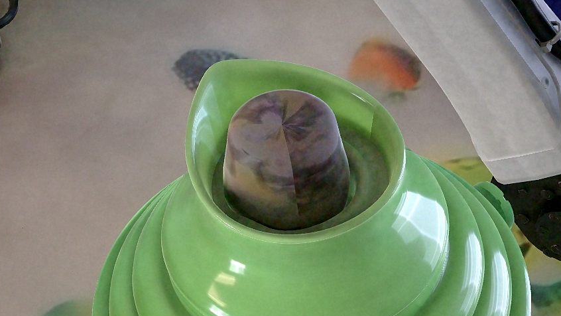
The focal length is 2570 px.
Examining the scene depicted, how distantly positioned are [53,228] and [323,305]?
50.1 centimetres

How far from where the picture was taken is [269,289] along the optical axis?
858 mm

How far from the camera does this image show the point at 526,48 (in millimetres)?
1167

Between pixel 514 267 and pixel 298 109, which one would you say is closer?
pixel 298 109

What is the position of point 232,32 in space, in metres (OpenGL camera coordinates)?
(-0.027, 0.069, -1.425)

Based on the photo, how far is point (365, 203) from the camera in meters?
0.87

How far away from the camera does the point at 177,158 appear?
136.6 centimetres

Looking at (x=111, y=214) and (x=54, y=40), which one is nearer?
(x=111, y=214)

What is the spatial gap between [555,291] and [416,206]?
42.3 cm

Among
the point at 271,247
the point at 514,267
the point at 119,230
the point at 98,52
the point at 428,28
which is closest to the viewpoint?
the point at 271,247

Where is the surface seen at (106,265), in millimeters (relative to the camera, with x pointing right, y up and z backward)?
(-63, -39, -938)

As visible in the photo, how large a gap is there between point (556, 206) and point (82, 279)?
257 millimetres

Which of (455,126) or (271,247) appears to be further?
(455,126)

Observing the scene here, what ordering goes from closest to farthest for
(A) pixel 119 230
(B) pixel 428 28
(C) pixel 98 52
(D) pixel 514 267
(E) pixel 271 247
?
1. (E) pixel 271 247
2. (D) pixel 514 267
3. (B) pixel 428 28
4. (A) pixel 119 230
5. (C) pixel 98 52

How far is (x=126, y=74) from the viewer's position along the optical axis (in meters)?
1.41

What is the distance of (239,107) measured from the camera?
88.9cm

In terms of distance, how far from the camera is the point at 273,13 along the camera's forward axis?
1433 millimetres

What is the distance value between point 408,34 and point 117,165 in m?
0.25

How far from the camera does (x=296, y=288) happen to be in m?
0.86

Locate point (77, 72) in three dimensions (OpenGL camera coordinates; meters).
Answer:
(-0.112, 0.047, -1.414)

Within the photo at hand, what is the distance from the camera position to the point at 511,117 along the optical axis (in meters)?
1.19

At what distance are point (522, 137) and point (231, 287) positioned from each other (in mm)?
354

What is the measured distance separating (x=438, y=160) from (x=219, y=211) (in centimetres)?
51.3
